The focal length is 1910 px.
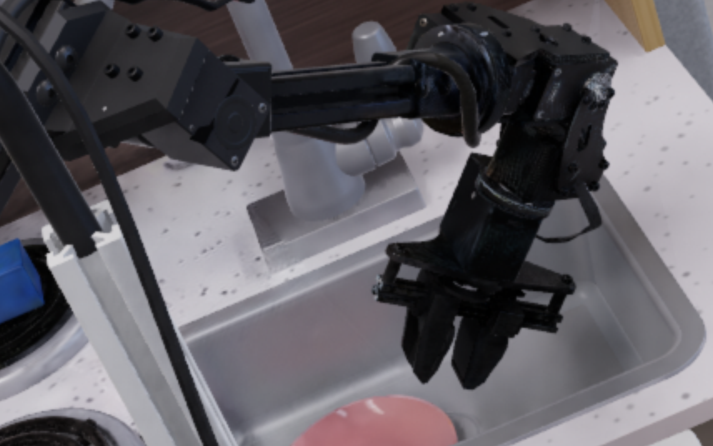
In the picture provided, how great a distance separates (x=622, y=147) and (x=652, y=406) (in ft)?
0.67

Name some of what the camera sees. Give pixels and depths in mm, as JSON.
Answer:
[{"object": "blue cube", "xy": [10, 297], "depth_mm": 1030}]

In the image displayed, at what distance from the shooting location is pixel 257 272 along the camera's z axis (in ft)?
3.39

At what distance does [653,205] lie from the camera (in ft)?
3.16

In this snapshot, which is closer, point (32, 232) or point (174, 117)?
point (174, 117)

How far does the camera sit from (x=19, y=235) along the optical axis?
114.3cm

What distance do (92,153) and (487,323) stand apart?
0.49m

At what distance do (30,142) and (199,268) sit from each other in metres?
0.58

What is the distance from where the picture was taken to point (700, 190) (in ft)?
3.15

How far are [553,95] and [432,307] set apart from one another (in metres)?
0.12

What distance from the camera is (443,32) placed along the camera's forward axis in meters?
0.82

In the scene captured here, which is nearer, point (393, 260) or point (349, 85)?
point (349, 85)

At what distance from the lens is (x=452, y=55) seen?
806 mm

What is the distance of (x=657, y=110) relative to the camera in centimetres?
102.8

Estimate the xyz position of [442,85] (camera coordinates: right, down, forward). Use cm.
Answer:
(3.6, -5.7, 79.8)

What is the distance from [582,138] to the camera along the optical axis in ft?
2.90

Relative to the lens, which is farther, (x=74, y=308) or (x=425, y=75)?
(x=425, y=75)

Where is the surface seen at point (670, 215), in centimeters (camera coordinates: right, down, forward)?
(15.7, -0.4, 95.4)
